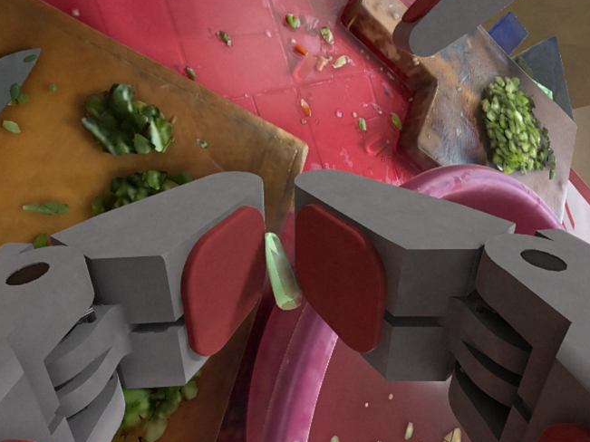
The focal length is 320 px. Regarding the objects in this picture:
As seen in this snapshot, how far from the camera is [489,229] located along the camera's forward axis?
0.220 ft

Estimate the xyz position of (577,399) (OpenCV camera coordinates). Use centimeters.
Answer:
(3.0, 1.8, 3.9)

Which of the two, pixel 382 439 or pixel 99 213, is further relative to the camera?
pixel 382 439

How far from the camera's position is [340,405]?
22.6cm

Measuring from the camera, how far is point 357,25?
11.82 inches

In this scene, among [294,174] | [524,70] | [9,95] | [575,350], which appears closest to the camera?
[575,350]

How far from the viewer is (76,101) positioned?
16.2 centimetres

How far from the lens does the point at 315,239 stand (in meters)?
0.081

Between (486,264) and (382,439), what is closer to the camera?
(486,264)

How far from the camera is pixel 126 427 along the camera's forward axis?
0.176 m

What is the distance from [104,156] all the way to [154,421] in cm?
15.3

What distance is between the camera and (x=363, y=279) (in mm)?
69

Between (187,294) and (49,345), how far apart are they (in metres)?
0.023

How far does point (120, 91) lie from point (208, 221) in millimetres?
153

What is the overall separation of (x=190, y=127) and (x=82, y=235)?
0.497ft

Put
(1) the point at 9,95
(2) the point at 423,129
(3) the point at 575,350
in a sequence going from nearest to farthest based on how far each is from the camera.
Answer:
(3) the point at 575,350, (1) the point at 9,95, (2) the point at 423,129

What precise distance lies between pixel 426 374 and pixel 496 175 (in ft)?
0.695

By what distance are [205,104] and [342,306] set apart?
0.174m

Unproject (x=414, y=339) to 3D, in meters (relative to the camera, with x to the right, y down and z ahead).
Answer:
(0.024, 0.023, 0.071)

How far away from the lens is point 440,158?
0.347 m

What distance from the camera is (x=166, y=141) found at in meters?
0.185

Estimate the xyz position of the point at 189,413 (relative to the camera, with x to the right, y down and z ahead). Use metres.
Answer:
(-0.065, 0.112, 0.206)

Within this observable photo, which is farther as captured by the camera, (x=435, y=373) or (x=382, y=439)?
(x=382, y=439)
